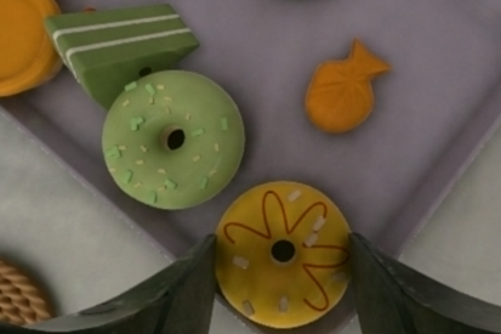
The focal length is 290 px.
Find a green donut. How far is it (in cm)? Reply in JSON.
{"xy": [146, 141], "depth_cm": 13.8}
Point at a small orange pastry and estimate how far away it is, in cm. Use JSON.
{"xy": [331, 101], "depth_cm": 14.8}
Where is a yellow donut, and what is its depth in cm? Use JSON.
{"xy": [273, 303], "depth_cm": 12.8}
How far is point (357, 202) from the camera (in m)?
0.16
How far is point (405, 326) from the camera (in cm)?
7.2
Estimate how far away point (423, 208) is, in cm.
14.7
